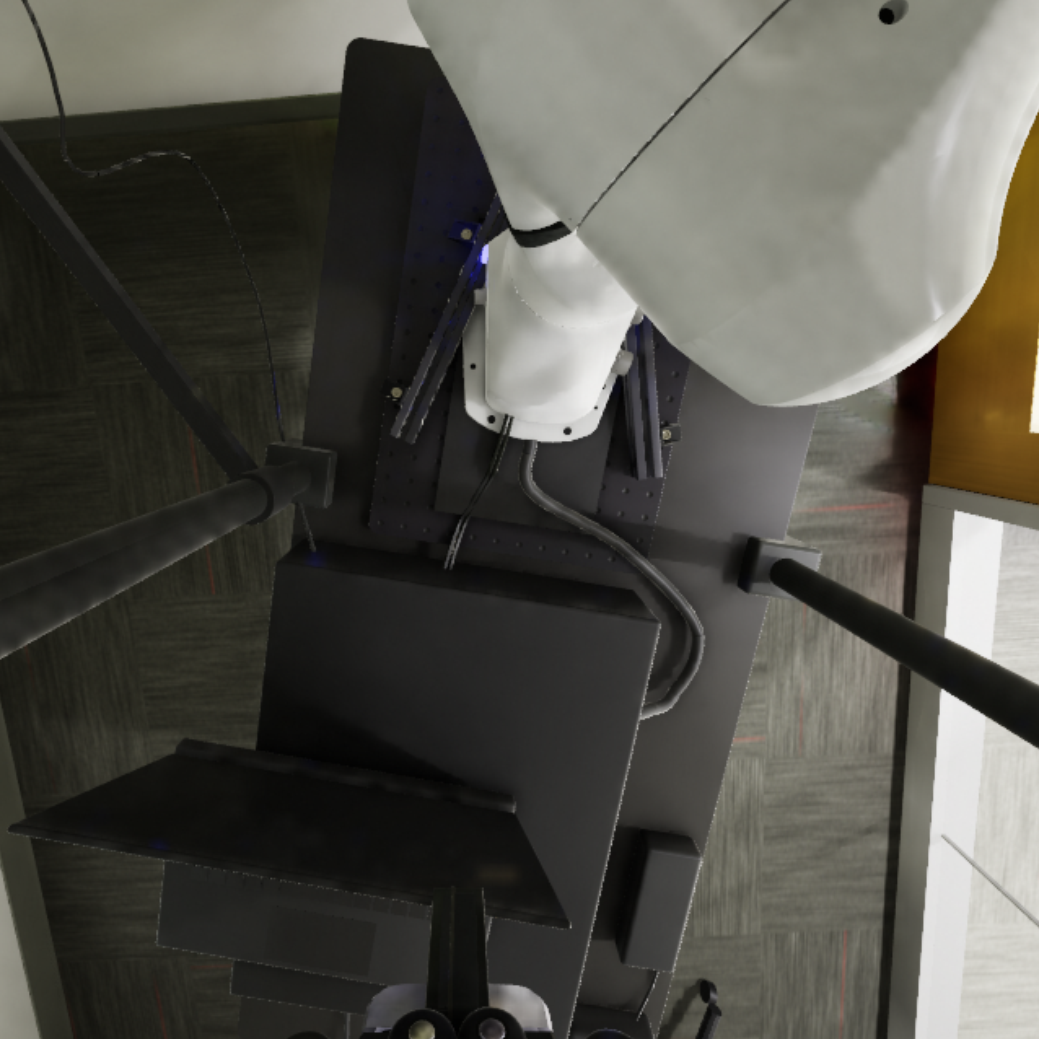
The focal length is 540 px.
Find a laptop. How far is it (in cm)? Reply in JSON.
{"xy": [354, 831], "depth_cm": 40.0}
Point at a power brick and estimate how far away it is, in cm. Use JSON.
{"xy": [650, 932], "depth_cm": 62.5}
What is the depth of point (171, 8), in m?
0.95
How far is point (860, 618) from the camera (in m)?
0.44
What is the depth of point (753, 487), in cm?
57.8
